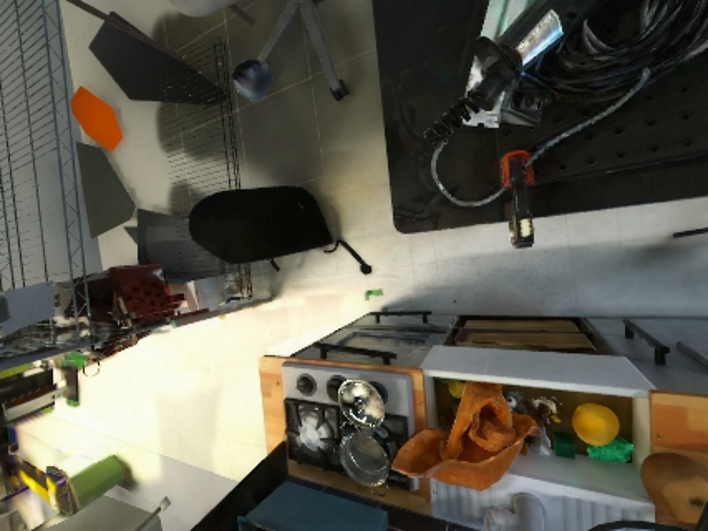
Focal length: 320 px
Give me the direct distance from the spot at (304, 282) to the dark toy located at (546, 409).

1012 mm

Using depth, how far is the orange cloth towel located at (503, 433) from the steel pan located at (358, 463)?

279 mm

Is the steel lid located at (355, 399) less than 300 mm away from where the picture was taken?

no

